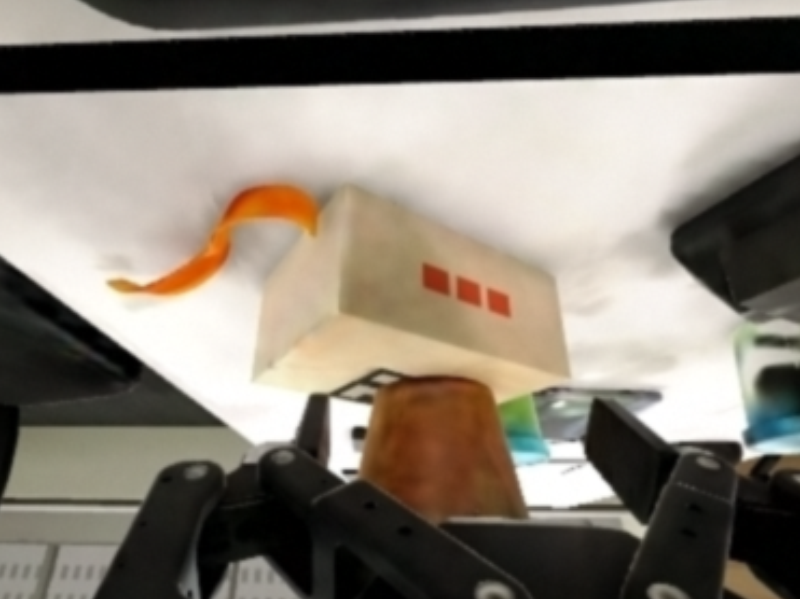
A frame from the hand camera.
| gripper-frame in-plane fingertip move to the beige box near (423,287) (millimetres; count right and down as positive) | [-7, -34] |
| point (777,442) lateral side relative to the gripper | right |
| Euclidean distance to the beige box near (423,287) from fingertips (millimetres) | 55 |
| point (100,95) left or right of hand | left |
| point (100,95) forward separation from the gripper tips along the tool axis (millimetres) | 28 |
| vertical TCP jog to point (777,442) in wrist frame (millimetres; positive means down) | 74 |
